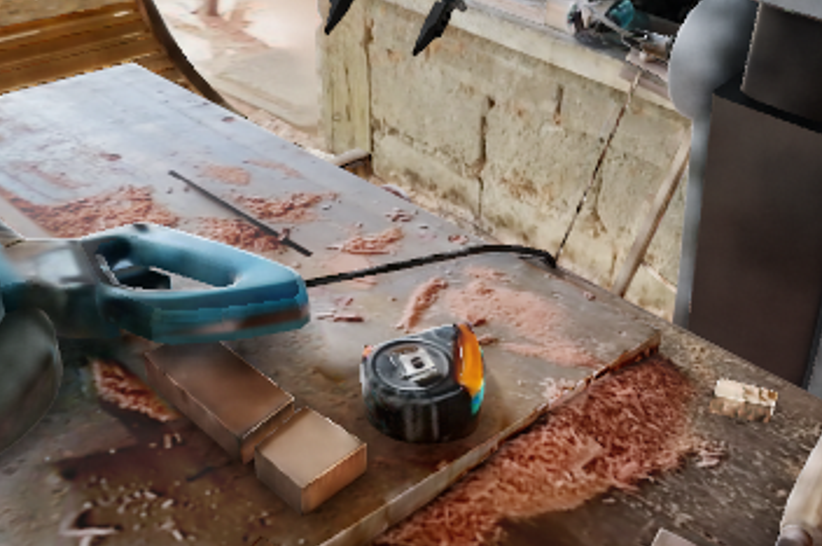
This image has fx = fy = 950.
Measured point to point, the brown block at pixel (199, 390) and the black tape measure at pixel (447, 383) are 0.162 m apart.
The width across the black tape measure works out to 0.084 m.
